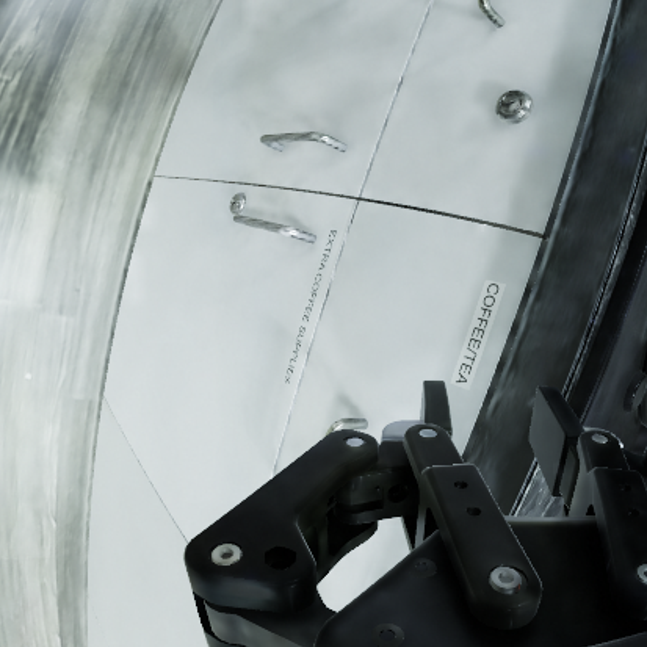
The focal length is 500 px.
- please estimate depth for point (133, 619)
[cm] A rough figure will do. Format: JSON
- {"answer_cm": 66}
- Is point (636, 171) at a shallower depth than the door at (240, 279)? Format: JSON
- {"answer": true}
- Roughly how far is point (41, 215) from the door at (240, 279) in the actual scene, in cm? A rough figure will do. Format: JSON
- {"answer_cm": 51}
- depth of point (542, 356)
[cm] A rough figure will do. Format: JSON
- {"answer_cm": 23}
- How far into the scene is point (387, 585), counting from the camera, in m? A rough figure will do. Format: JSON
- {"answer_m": 0.07}
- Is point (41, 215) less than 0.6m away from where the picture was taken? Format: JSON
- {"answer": false}
